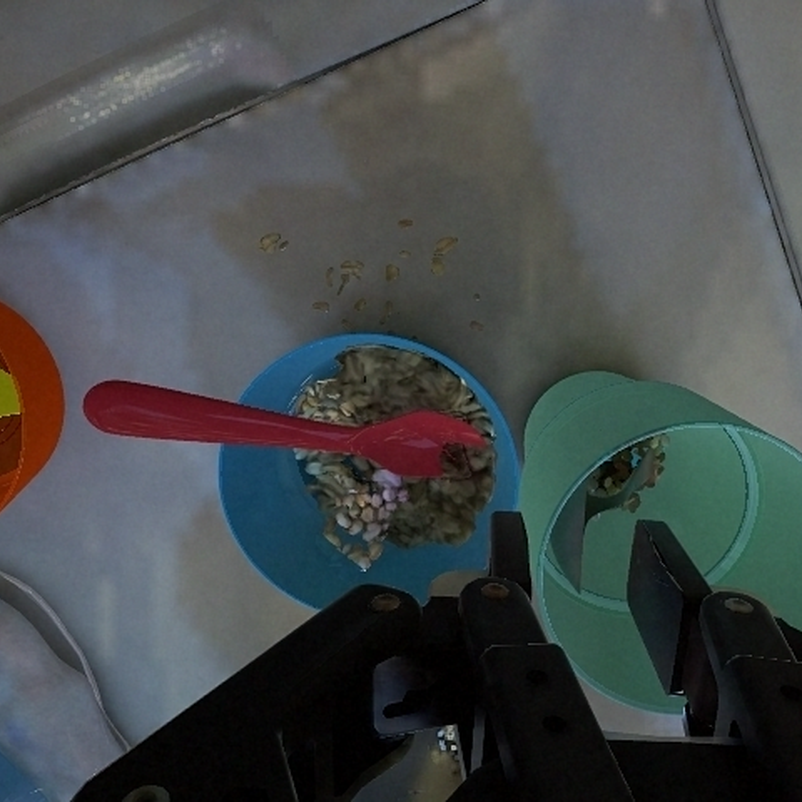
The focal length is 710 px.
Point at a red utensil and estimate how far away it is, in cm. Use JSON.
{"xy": [149, 416], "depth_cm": 25.6}
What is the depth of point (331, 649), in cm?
10.2
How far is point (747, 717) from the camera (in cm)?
9.1
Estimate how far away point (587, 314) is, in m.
0.315
